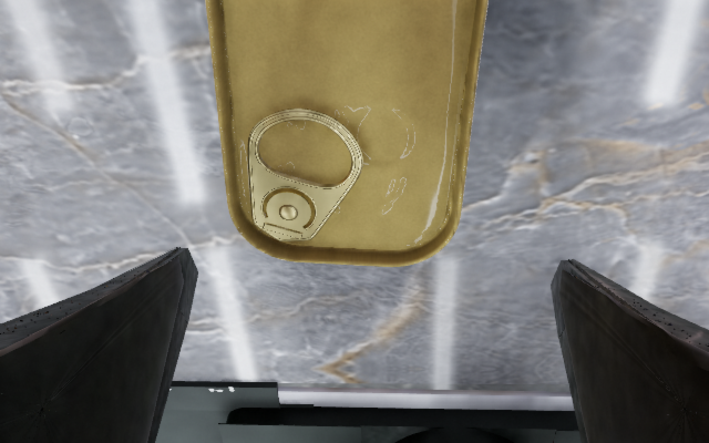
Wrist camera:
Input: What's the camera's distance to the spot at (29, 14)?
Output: 17.2 cm.
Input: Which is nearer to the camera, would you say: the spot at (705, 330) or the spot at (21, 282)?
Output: The spot at (705, 330).
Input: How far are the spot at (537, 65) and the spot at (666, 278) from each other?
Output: 9.7 cm.
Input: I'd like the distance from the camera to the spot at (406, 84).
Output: 12.8 cm.
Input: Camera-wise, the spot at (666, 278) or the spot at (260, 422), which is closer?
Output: The spot at (666, 278).
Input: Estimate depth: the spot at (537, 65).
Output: 17.3 cm.
